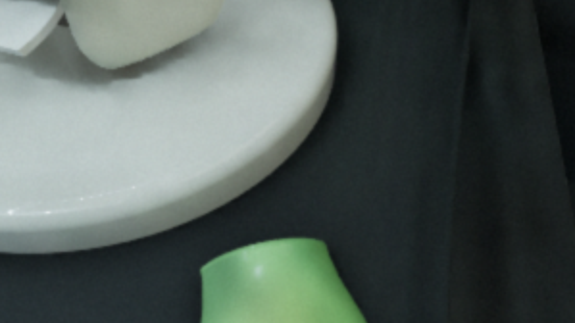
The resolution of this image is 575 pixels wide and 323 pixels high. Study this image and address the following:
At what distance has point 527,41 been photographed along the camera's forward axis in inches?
6.64

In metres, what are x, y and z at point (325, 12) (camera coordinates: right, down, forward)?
(0.011, -0.041, 0.155)

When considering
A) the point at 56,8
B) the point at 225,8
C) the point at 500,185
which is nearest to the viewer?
the point at 56,8

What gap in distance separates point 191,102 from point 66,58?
3.6cm

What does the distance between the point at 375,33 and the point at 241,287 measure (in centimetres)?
9.9

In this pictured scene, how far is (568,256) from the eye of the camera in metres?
0.119

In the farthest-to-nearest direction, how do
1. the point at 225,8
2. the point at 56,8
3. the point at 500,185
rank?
the point at 225,8 → the point at 500,185 → the point at 56,8

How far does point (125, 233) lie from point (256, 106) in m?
0.041

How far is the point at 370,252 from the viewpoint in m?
0.119

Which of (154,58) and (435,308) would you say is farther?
(154,58)

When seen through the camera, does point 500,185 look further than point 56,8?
Yes

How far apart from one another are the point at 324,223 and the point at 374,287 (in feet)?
0.062

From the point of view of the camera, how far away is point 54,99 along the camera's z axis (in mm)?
128

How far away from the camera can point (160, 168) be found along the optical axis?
0.385ft

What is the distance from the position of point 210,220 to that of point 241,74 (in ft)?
0.121

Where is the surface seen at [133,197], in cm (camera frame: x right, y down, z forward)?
(-3.2, 0.7, 11.3)

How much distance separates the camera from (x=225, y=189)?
123 mm

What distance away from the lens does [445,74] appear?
0.158 metres

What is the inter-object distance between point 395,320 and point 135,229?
5.8 centimetres

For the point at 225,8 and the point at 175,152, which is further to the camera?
the point at 225,8

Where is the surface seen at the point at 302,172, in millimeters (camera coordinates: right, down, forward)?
(4, 3, 134)

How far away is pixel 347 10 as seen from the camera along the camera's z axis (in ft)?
0.586

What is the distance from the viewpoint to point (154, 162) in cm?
11.8
